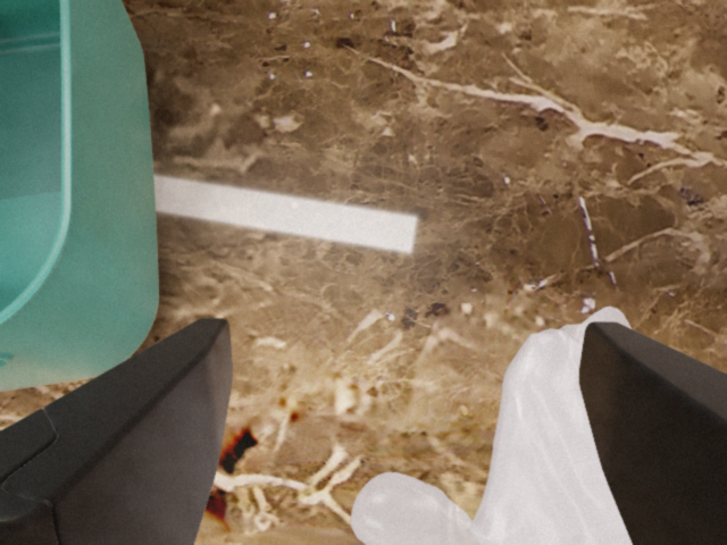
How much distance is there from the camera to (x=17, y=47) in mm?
447

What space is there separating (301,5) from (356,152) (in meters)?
0.108

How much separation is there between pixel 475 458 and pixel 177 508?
1.014ft

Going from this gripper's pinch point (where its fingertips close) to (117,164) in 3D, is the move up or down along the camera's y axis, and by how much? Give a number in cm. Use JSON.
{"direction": "up", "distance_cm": 6.2}

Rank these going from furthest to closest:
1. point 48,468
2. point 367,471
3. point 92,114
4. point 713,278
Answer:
point 713,278 > point 367,471 > point 92,114 > point 48,468

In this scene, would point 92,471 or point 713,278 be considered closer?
point 92,471

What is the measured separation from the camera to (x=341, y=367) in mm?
390

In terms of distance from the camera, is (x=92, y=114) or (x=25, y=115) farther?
(x=25, y=115)

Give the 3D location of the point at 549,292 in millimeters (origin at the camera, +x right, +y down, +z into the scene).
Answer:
(102, 11, 401)

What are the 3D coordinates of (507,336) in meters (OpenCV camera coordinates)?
(0.077, 0.035, 0.394)

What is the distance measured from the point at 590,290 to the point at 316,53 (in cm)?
21.5

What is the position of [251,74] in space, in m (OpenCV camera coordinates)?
(-0.068, -0.120, 0.444)

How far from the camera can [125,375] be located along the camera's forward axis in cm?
8.2

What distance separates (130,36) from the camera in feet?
1.304

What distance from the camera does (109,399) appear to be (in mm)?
76

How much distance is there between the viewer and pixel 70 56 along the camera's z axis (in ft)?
0.914

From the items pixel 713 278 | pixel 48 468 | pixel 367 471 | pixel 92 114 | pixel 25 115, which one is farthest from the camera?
pixel 25 115

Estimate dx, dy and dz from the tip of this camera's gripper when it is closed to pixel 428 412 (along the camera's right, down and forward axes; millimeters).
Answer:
(28, 61, 273)

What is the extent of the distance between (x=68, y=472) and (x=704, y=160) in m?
0.433

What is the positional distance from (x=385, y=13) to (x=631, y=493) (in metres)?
0.412

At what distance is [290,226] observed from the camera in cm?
41.4

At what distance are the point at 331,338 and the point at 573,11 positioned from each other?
10.00 inches

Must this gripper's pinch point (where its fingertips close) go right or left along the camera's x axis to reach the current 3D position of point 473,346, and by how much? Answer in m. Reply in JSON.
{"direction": "right", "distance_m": 0.052}

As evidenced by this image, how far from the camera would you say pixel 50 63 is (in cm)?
44.3

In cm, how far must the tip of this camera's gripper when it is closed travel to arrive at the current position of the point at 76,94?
22.8

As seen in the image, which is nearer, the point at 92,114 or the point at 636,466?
the point at 636,466

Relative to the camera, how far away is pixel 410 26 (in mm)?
453
